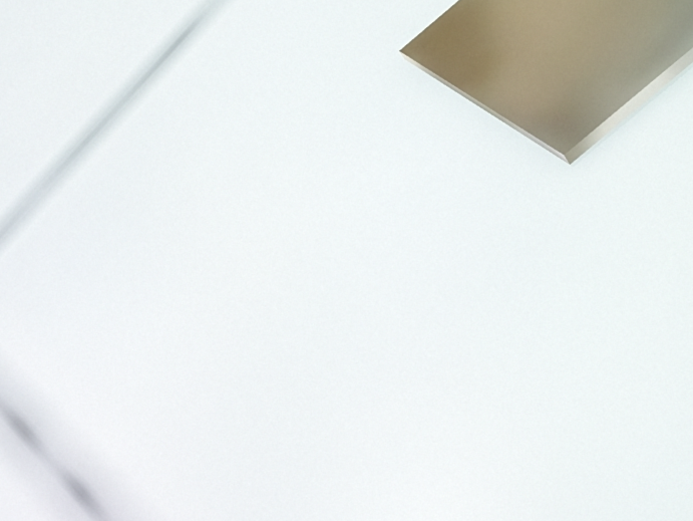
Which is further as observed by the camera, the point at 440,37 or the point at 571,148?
the point at 440,37

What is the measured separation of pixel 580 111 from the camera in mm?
235

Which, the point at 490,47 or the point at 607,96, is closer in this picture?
the point at 607,96

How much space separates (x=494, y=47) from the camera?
0.260m

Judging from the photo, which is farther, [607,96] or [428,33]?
[428,33]

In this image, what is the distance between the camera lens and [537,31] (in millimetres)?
255

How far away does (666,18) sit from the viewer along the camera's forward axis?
0.238 metres

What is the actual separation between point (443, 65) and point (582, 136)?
0.147 feet

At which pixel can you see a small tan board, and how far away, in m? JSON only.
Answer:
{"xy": [548, 16], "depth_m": 0.257}

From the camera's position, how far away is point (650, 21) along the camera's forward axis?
0.240m

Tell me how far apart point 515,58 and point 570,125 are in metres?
0.026

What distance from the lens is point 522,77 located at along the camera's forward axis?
24.9 centimetres

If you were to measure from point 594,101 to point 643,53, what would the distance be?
13mm

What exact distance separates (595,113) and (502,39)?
0.036m

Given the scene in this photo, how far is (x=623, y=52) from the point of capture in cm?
23.8

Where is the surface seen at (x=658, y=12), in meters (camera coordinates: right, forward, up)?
(0.059, 0.240, 0.047)

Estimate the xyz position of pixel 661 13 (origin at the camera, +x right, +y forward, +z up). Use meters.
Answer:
(0.060, 0.239, 0.047)

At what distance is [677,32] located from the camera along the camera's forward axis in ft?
0.767
